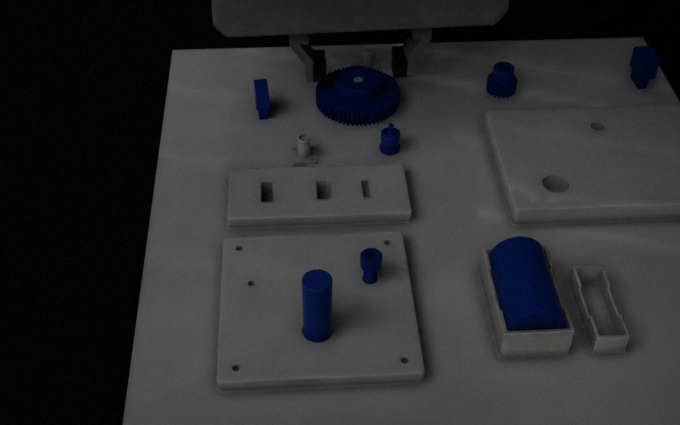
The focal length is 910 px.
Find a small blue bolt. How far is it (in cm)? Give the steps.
Pixel: (366, 261)
Endpoints: (371, 247), (371, 284)
Span in the image = 284 - 247 = 37 px
Actual span ≈ 2.2 cm
Depth = focal length × actual span / span in the image = 910 × 2.2 / 37 = 54.1 cm
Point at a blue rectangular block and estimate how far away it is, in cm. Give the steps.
Pixel: (639, 76)
Endpoints: (637, 88), (649, 45)
Span in the image = √((649 - 637)² + (88 - 45)²) = 45 px
Actual span ≈ 3.3 cm
Depth = focal length × actual span / span in the image = 910 × 3.3 / 45 = 66.7 cm
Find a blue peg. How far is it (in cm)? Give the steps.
Pixel: (316, 309)
Endpoints: (302, 306), (331, 306)
Span in the image = 331 - 302 = 29 px
Actual span ≈ 1.5 cm
Depth = focal length × actual span / span in the image = 910 × 1.5 / 29 = 47.1 cm
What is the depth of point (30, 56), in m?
0.729
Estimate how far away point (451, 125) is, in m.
0.656
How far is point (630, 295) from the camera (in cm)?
53.6
